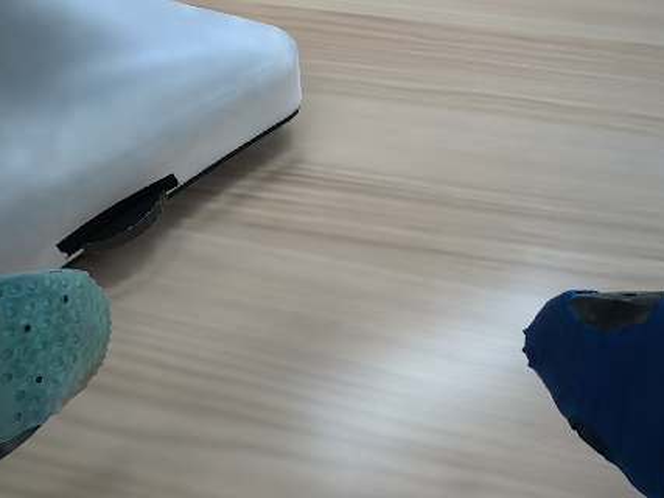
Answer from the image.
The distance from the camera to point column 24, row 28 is 145 millimeters.
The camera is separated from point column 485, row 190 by 186 millimeters.
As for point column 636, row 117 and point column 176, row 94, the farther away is point column 636, row 117.
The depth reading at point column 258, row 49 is 168 millimeters.
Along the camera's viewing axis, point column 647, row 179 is 192 millimeters out.
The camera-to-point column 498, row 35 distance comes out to 257 millimeters.
